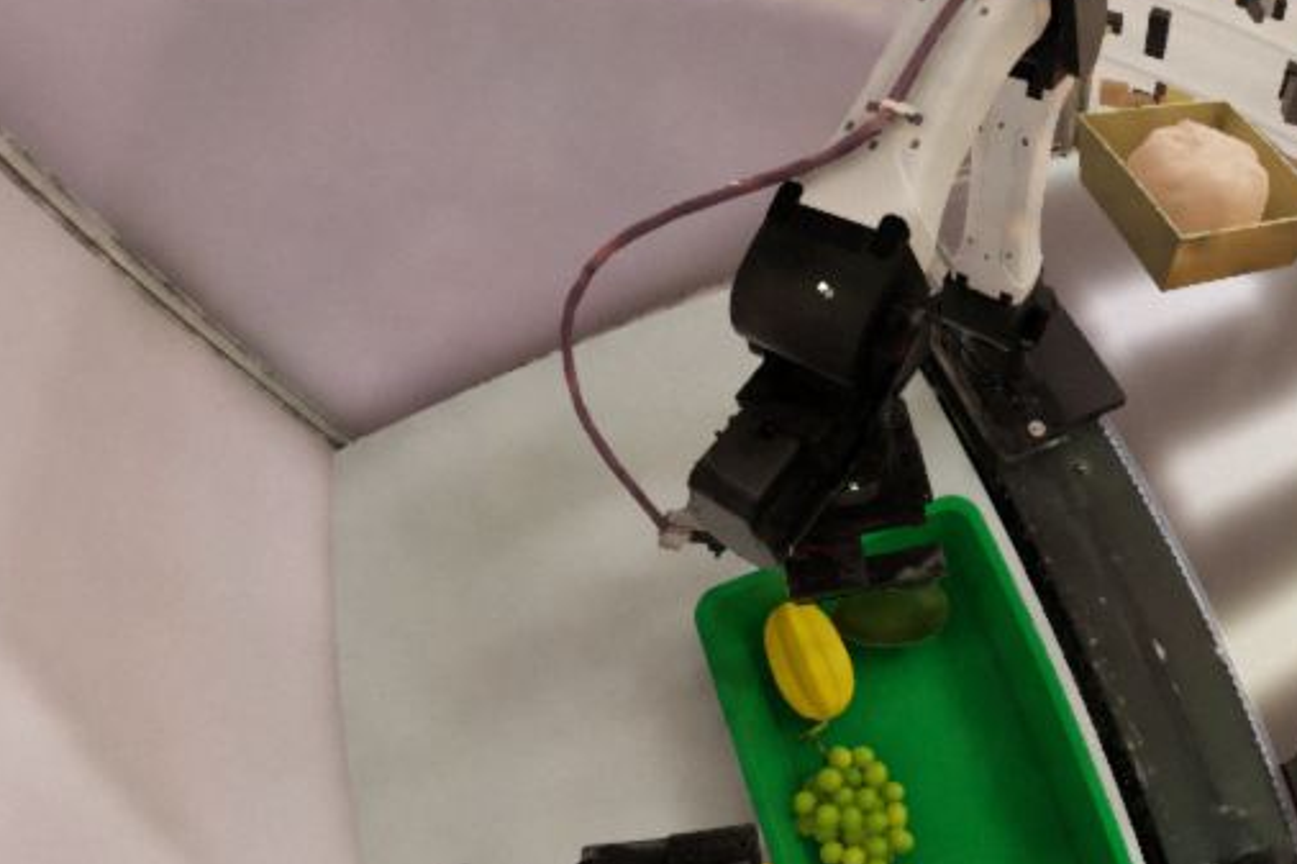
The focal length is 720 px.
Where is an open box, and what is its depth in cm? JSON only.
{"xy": [1118, 191], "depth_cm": 65.5}
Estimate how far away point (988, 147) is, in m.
0.405
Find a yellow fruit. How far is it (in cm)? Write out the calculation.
Location: (816, 652)
Edges: (781, 605), (836, 714)
Size in pixels = sqrt((836 - 781)**2 + (714 - 605)**2) = 122 px
Actual size ~ 10.2 cm
Distance from the camera = focal length * actual size / size in pixels = 720 * 10.2 / 122 = 60.2 cm
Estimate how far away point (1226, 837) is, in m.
0.460
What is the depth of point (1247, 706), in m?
0.498
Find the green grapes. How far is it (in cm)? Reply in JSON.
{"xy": [854, 806], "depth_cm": 53.2}
